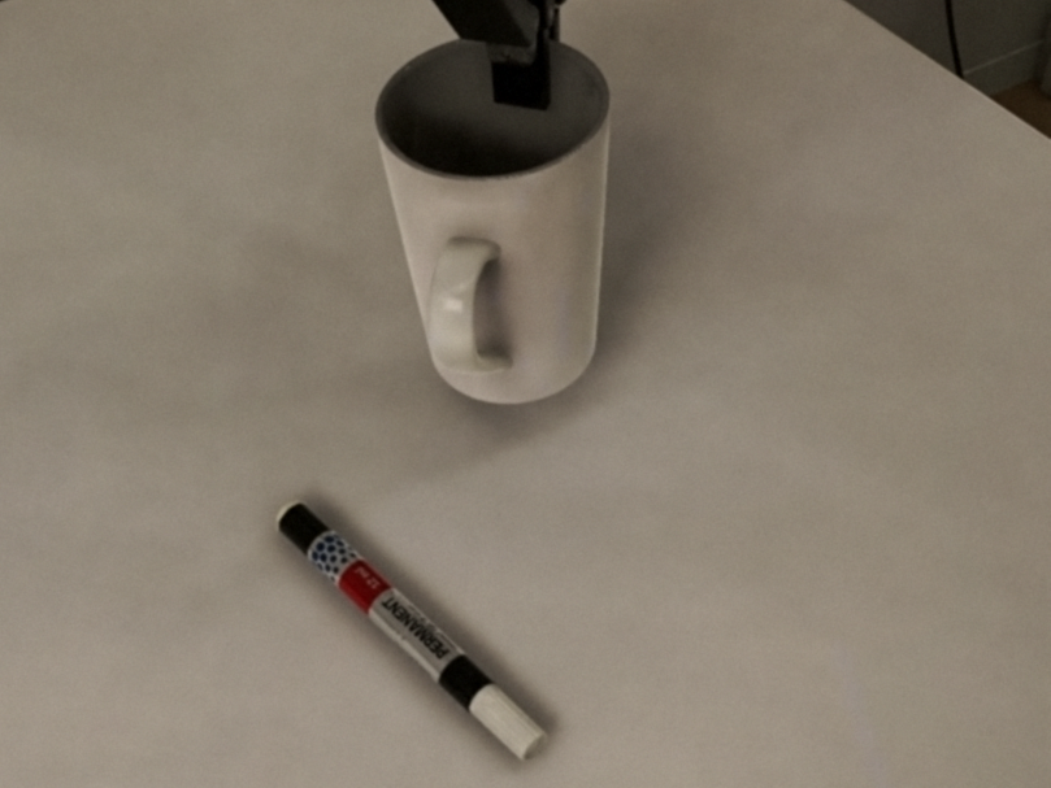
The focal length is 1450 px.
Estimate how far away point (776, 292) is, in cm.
67.0
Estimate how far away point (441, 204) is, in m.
0.51
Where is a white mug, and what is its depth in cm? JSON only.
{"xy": [498, 281], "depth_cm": 53.2}
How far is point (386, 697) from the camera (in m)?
0.54
